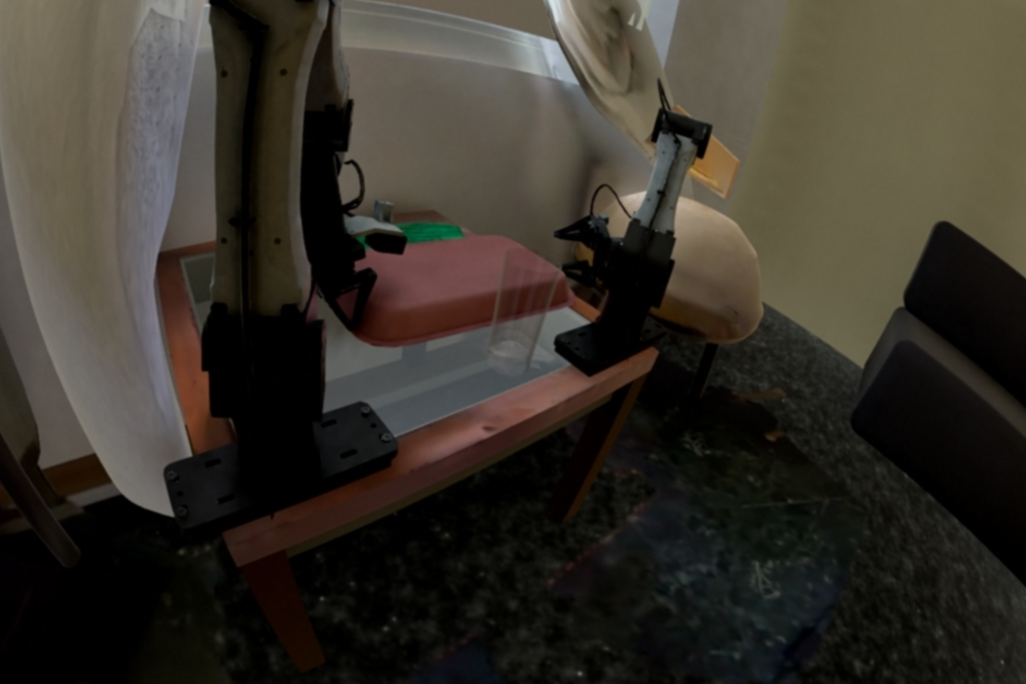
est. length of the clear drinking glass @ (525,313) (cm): 15
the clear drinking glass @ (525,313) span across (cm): 6
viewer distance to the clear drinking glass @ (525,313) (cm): 48
